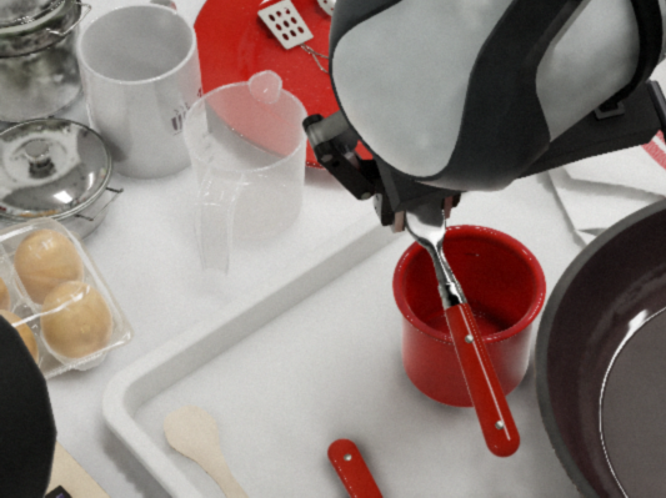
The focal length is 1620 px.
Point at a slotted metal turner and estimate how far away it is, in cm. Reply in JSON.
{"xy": [298, 40], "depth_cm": 122.8}
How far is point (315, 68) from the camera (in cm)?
121.2
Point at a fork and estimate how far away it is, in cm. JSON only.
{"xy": [430, 229], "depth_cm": 90.7}
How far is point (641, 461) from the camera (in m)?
0.980
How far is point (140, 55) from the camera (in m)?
1.154
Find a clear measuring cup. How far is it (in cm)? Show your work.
Pixel: (233, 140)
Opposite edges: (239, 82), (258, 240)
Span in pixels = √((258 − 239)² + (240 − 82)²) = 159 px
Real span ≈ 10.7 cm
Distance = focal length × real span / span in pixels = 1620 × 10.7 / 159 = 109.0 cm
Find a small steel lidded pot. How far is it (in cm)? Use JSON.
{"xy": [93, 217], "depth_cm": 109.6}
